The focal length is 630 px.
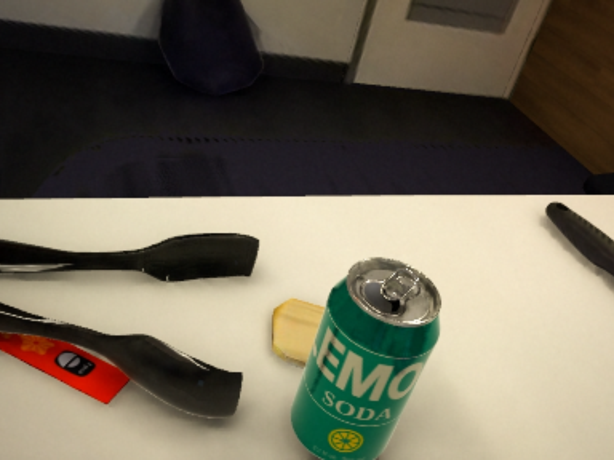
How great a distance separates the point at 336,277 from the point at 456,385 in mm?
136

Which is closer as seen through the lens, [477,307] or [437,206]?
[477,307]

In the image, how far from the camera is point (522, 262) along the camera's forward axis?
2.047 ft

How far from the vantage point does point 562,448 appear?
1.440ft

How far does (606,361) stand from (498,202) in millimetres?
241

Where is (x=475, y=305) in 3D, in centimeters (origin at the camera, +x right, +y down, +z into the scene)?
(14.8, 6.7, 54.9)

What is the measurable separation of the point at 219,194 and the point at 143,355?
1.598 metres

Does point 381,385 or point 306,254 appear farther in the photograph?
point 306,254

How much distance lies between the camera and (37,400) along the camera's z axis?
381 millimetres

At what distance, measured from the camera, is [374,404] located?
1.143 feet

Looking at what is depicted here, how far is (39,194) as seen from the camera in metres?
1.758

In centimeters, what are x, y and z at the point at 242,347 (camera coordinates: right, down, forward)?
(-4.5, 8.3, 45.0)

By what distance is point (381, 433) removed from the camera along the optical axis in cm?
36.8

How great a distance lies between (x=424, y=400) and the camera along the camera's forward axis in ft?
1.467

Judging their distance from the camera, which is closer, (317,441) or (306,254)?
(317,441)

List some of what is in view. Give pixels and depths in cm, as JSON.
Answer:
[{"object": "green soda can", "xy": [360, 377], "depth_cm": 33.8}]

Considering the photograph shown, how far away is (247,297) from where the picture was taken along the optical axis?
19.37 inches

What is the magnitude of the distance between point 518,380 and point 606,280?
8.57 inches
